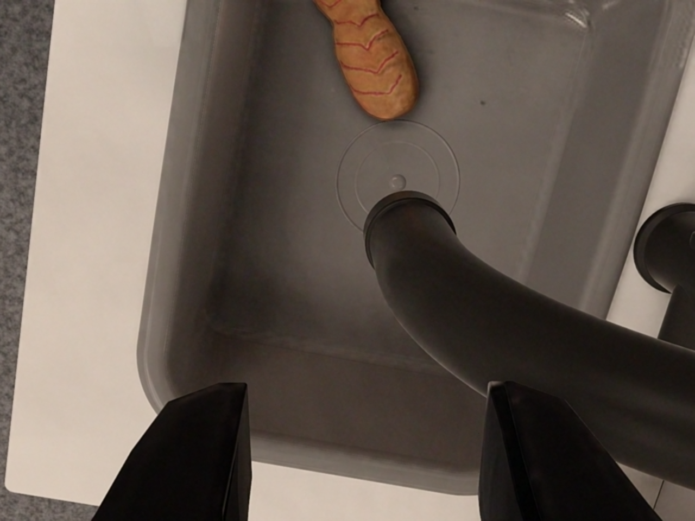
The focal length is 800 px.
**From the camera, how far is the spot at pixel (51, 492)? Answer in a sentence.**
The camera is separated from the spot at pixel (51, 492) by 341 mm.

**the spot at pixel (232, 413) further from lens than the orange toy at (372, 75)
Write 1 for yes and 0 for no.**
0

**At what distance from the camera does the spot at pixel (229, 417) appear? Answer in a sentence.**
The spot at pixel (229, 417) appears at a camera distance of 112 mm.

